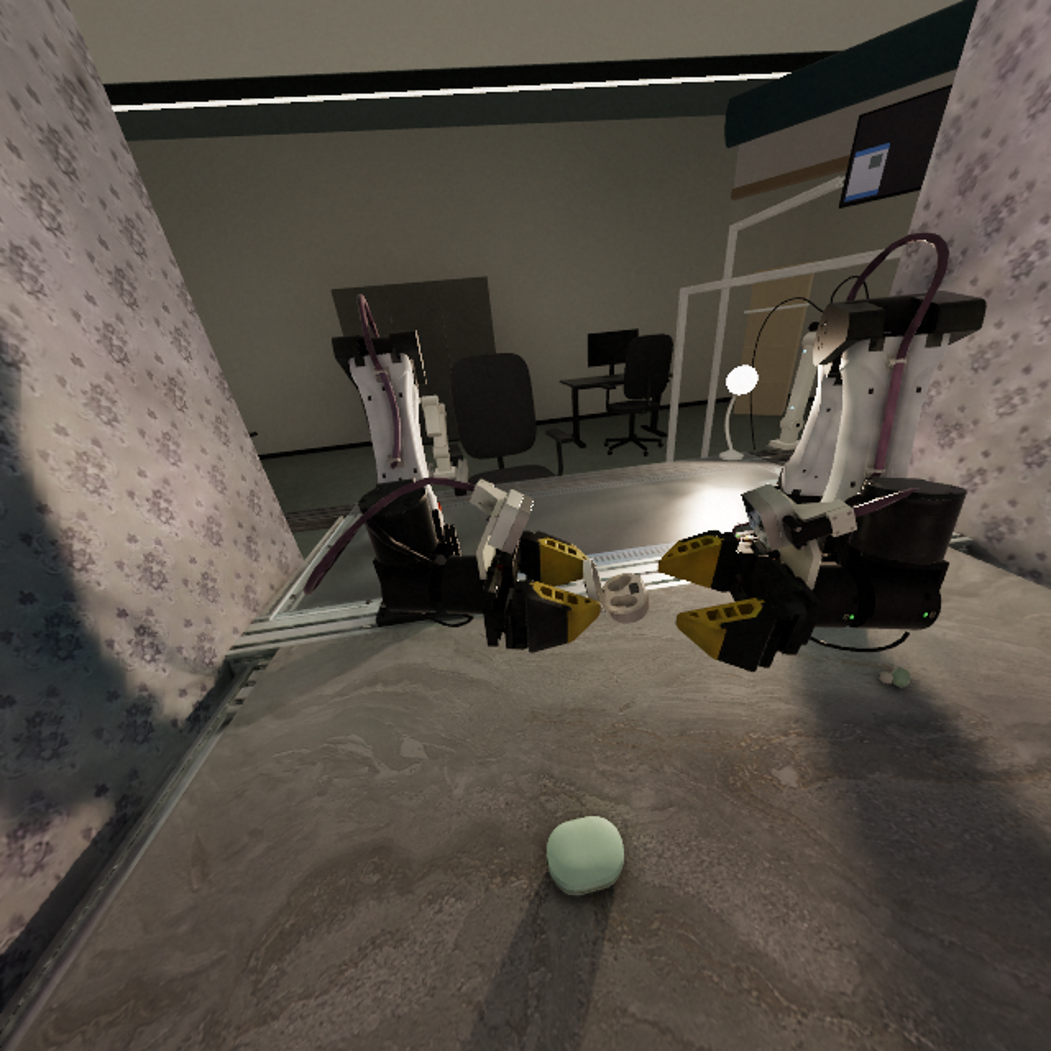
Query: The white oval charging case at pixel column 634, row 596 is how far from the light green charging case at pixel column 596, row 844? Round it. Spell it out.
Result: Nineteen centimetres.
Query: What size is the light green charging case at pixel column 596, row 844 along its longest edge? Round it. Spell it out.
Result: Six centimetres.
